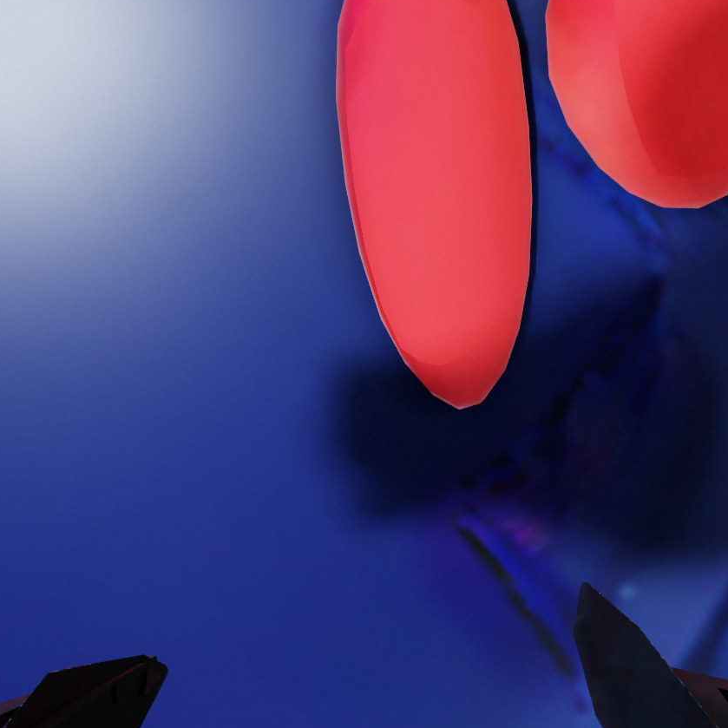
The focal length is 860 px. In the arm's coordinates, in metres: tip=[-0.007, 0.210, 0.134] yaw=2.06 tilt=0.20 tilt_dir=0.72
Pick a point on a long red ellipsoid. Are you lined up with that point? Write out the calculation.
Long red ellipsoid: at (450, 262)
Spot straight below the gripper: (334, 389)
Error right in the image ≈ 0.026 m
Error up in the image ≈ 0.037 m
Image right, in the arm's axes = (cos(yaw), sin(yaw)) = (cos(2.06), sin(2.06)) = (-0.470, 0.883)
Image up, in the arm's axes = (-sin(yaw), cos(yaw)) = (-0.883, -0.470)
Move = error right * image right + error up * image up = 0.026 * (-0.470, 0.883) + 0.037 * (-0.883, -0.470) = (-0.045, 0.006) m
Target = tip + move = (-0.007, 0.210) + (-0.045, 0.006) = (-0.052, 0.216) m
Distance to move = sqrt((-0.045)^2 + 0.006^2) = 0.045 m
Lined up (within 0.02 m)? 0.045 >= 0.02, so no
